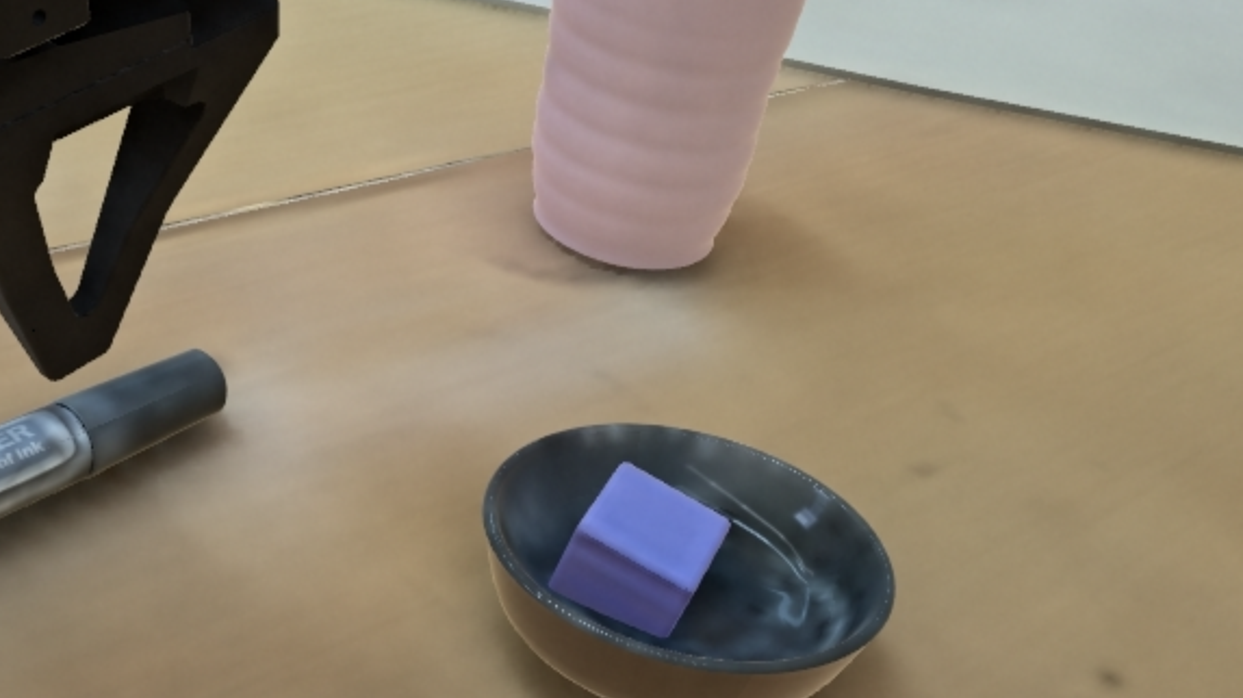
I'd like to know the width of the purple block. 1.1 inches
Which lies at the greater depth: the pink plastic cup or the purple block? the pink plastic cup
In the actual world, the pink plastic cup seen at x=641, y=154 is how far from the purple block seen at x=634, y=571? 7.1 inches
